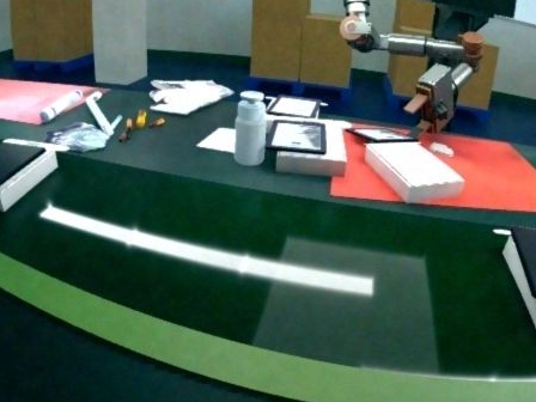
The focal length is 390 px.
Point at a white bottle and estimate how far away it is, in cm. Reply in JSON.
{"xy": [248, 117], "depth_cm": 69.8}
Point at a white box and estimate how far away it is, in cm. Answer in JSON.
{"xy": [406, 174], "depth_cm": 64.2}
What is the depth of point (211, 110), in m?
1.025
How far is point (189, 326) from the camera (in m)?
0.379
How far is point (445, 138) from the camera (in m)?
0.916
